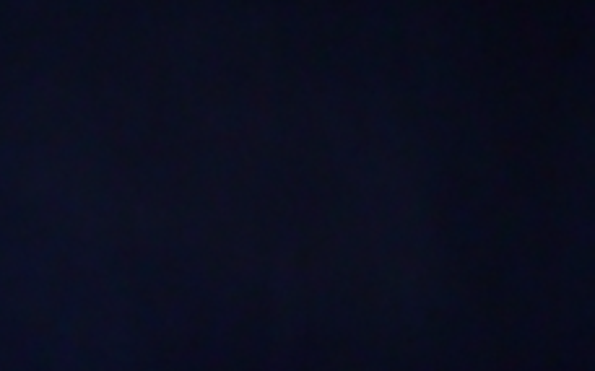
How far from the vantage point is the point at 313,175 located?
23mm

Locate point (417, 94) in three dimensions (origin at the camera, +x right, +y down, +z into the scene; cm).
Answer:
(0.3, -0.2, 2.1)

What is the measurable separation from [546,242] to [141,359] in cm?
1.6

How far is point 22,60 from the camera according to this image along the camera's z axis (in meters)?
0.025

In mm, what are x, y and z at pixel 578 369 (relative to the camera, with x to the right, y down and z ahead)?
(10, 7, 28)

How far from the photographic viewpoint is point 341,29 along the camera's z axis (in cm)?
2.1

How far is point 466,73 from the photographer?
21 mm

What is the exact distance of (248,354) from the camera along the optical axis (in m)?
0.028

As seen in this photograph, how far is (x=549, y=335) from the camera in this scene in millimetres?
26

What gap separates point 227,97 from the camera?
2.3 centimetres

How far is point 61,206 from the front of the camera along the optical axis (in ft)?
0.091

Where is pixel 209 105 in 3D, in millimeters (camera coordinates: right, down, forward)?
(-2, -2, 23)

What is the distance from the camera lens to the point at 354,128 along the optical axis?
0.073ft
